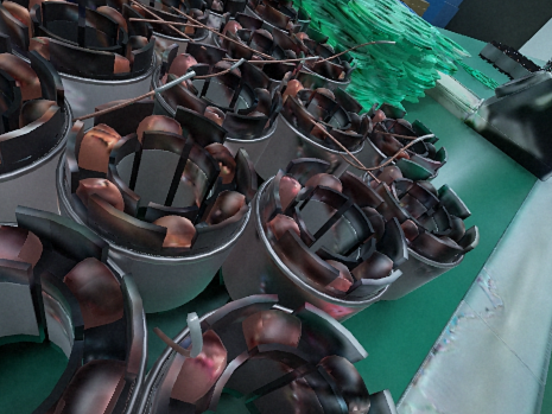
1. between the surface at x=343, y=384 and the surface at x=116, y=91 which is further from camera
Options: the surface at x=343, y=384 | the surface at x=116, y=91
the surface at x=116, y=91
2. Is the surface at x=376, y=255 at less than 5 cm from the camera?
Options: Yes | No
No
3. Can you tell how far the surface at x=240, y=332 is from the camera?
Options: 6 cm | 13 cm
6 cm
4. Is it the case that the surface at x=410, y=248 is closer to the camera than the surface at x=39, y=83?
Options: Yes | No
No
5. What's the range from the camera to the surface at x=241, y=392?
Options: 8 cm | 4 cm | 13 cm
8 cm
